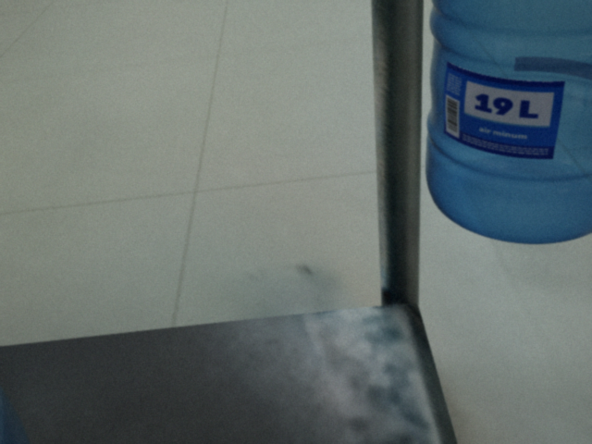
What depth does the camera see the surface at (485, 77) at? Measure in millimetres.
685 millimeters
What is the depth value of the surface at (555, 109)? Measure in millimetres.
668 millimeters
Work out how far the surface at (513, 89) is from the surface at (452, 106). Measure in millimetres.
84 millimeters
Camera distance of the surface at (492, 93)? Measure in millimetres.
687 millimeters
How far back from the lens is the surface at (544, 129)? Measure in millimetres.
683 millimeters
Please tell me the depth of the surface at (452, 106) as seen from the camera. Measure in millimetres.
740 millimeters
